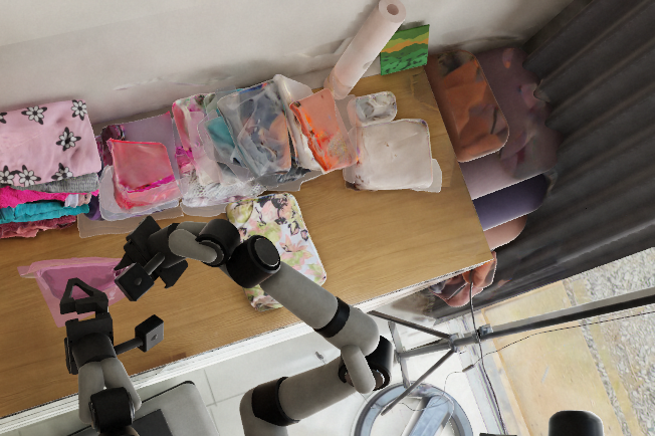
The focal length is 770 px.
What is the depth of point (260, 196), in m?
1.589
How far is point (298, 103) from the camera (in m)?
1.512
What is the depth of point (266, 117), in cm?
150.6
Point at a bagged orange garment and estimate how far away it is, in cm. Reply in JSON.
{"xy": [325, 137], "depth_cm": 157.0}
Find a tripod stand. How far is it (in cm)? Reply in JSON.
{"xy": [449, 341], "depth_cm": 237.4}
